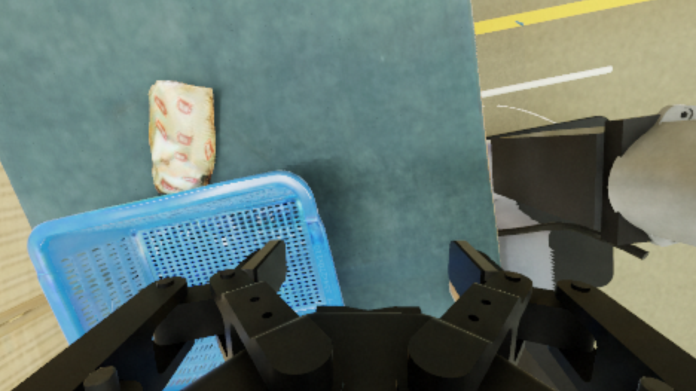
The blue basket at x=52, y=238 lies at roughly 33.4 centimetres from the camera.
The depth of the food package at x=192, y=140 is 37.3 centimetres.
Of the spot at x=8, y=185 and the spot at x=595, y=226, nearest the camera position is the spot at x=595, y=226.
The spot at x=192, y=363 lies at roughly 39.8 centimetres from the camera.
The distance between the lens and the spot at x=478, y=286 is 7.8 centimetres.
Of the spot at x=295, y=219 and the spot at x=37, y=326, the one sitting further away is the spot at x=37, y=326.
The camera is separated from the spot at x=237, y=152 by 39.9 centimetres.
